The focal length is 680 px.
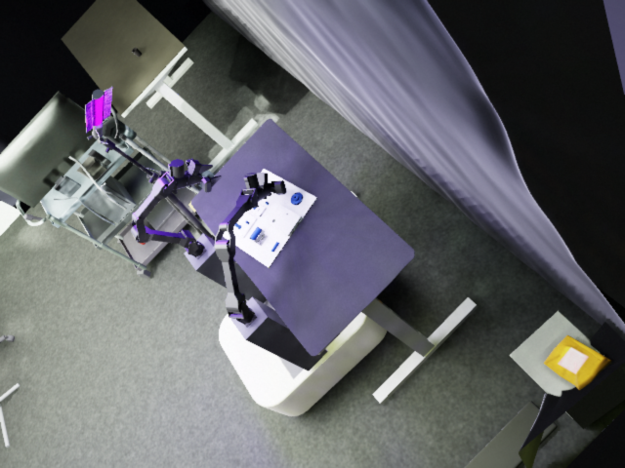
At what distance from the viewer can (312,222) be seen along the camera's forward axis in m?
3.00

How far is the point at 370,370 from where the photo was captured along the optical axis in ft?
11.55

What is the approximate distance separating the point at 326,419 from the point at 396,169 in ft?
4.86

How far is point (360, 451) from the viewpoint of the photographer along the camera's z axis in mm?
3365

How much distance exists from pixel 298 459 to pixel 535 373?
140.3cm

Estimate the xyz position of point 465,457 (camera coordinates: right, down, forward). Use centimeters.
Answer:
(70.2, 103.0, 310.6)

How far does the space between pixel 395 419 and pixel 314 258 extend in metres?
1.00

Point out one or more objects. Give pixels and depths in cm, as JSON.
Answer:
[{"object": "padded envelope", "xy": [576, 367], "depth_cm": 261.1}, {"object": "table", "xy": [131, 31], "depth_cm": 436.8}, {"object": "monitor", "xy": [37, 161], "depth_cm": 383.7}]

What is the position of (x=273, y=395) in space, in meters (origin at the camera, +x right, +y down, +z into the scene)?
(-0.194, 0.812, 3.395)

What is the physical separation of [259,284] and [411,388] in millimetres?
984

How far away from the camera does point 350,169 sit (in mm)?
4140

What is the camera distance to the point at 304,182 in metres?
3.12

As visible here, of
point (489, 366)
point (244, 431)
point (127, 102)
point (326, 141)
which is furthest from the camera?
point (326, 141)

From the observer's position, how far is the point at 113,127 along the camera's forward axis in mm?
3858

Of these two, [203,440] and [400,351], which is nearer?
[400,351]

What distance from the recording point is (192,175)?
2945mm

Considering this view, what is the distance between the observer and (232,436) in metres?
3.77
